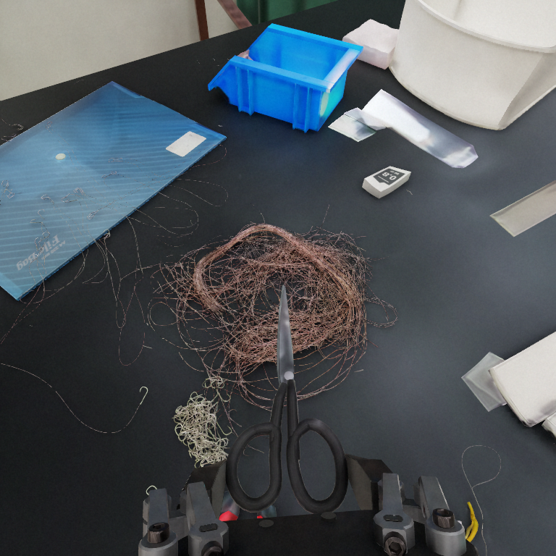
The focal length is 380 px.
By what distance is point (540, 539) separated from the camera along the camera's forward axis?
0.283 metres

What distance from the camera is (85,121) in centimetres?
55.0

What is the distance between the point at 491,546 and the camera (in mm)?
280

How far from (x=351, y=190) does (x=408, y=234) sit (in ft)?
0.310

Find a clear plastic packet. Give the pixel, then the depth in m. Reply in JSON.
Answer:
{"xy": [419, 132], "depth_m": 0.554}

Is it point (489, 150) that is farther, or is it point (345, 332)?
point (489, 150)

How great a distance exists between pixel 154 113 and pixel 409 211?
0.395m

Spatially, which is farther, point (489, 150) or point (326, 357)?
point (489, 150)

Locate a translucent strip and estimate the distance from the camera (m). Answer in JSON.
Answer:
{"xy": [533, 215], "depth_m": 0.466}

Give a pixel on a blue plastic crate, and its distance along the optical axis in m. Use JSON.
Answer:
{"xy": [300, 92], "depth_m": 0.518}

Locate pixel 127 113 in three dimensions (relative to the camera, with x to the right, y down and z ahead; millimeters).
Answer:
(-224, -245, 565)

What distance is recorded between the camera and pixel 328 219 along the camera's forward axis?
45.8cm

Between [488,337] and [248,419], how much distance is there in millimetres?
246

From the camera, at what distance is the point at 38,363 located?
35.1 centimetres

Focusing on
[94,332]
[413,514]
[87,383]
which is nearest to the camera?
[413,514]

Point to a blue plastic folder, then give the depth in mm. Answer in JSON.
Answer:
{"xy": [90, 119], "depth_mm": 553}

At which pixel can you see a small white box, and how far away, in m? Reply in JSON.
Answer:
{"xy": [383, 186], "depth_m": 0.471}

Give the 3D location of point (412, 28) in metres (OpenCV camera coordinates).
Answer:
(0.202, -0.375, 0.571)

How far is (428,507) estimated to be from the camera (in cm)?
11.3

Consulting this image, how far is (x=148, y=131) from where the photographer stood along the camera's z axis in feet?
1.785

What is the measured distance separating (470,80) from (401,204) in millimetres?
224

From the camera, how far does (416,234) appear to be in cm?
44.7

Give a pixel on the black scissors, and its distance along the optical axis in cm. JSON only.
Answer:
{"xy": [286, 386], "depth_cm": 22.9}
